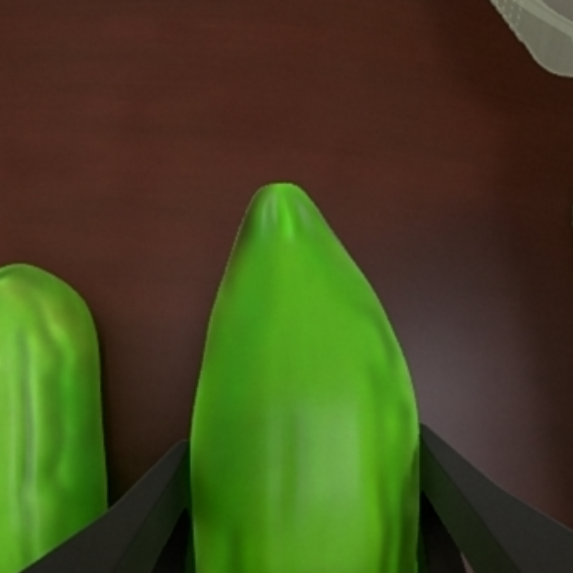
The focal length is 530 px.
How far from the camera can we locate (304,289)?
0.334 ft

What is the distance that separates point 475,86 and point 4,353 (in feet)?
0.692

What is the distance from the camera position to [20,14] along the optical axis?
0.730 ft

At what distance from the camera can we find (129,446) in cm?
16.6

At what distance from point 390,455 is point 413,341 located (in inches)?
3.63

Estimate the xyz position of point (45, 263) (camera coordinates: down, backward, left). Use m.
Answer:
(-0.010, -0.184, 0.090)

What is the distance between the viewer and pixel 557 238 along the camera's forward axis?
0.639 ft

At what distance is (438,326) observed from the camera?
0.597 ft

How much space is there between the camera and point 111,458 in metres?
0.165

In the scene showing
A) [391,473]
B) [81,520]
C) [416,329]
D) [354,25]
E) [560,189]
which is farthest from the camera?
[354,25]

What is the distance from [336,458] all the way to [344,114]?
15.5 cm

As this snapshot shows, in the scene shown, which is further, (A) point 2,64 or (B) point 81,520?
(A) point 2,64

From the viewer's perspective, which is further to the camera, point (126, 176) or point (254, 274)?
point (126, 176)

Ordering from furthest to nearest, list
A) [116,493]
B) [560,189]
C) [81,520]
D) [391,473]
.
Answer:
[560,189], [116,493], [81,520], [391,473]

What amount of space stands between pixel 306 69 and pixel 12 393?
169mm

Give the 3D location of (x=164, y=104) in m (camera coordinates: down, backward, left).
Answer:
(-0.076, -0.205, 0.050)

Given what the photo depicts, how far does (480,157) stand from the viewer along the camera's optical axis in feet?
0.667

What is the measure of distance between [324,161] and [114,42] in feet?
0.372

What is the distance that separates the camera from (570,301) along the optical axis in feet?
0.614

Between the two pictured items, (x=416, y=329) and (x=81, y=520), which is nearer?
(x=81, y=520)

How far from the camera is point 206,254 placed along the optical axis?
187 mm

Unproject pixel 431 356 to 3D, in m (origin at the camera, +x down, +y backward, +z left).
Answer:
(0.024, -0.179, -0.051)
